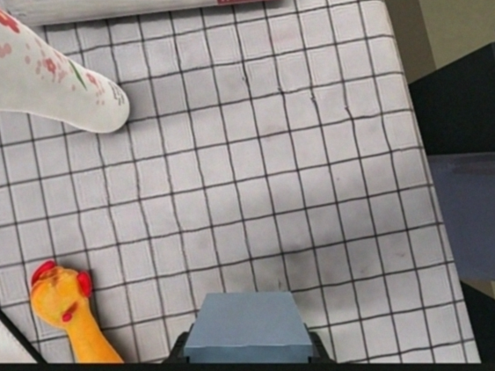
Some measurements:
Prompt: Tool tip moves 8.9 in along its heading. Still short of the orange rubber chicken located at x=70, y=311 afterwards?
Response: no

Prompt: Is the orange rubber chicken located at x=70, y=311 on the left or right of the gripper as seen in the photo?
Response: left

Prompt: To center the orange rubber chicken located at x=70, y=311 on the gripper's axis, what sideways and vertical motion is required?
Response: left 7.6 in; down 1.1 in

